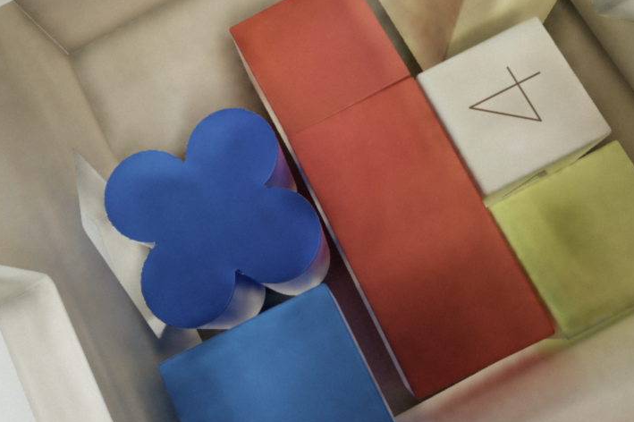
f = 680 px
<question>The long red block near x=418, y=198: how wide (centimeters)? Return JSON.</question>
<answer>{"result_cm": 3.0}</answer>
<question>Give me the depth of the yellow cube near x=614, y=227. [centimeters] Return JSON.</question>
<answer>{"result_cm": 13.0}</answer>
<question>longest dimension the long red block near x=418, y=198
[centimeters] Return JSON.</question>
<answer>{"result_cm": 5.8}</answer>
